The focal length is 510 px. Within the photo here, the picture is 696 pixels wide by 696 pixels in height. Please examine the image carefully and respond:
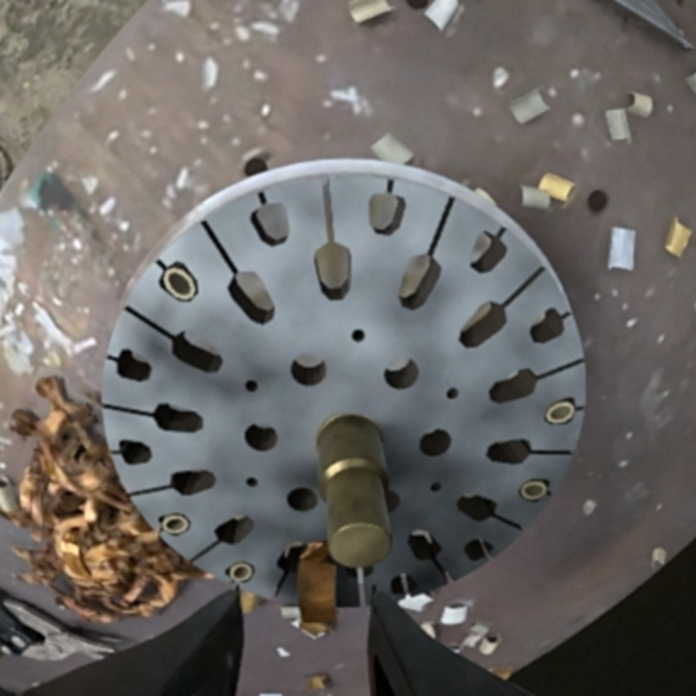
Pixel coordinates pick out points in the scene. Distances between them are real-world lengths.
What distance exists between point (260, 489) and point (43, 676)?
0.402m

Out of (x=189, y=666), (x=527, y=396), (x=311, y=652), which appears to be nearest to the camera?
(x=189, y=666)

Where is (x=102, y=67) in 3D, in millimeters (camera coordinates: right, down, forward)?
(-101, -114, 168)

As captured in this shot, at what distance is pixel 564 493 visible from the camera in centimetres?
25.7

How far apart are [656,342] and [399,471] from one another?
17.9 centimetres

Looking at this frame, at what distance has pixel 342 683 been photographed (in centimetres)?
31.5

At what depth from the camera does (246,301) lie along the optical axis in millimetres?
117

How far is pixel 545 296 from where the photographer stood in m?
0.113

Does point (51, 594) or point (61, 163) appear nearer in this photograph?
point (61, 163)

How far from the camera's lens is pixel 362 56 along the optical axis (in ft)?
0.570

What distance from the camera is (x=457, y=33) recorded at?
17.1 cm

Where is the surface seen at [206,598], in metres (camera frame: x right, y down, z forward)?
(-0.083, 0.154, 0.275)

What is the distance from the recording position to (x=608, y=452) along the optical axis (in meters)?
0.250

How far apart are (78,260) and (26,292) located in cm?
3.5

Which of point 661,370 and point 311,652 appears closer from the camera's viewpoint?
point 661,370

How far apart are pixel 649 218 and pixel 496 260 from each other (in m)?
0.147

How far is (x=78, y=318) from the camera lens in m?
0.207
